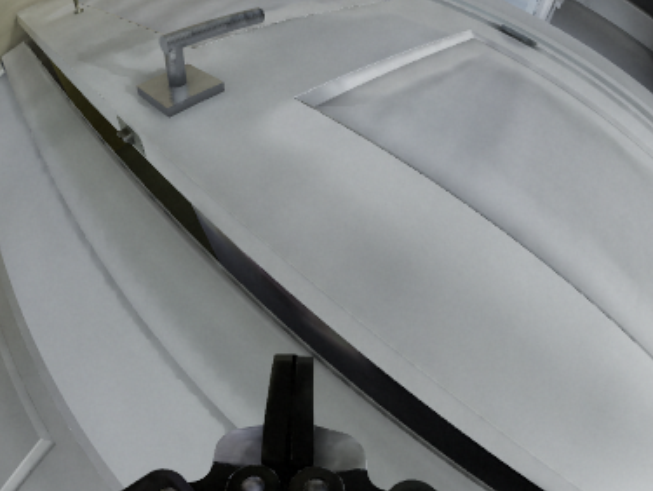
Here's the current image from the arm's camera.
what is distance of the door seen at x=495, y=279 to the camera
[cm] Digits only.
21.5
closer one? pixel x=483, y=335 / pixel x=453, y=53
pixel x=483, y=335
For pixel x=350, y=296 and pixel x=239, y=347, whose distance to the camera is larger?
pixel x=239, y=347
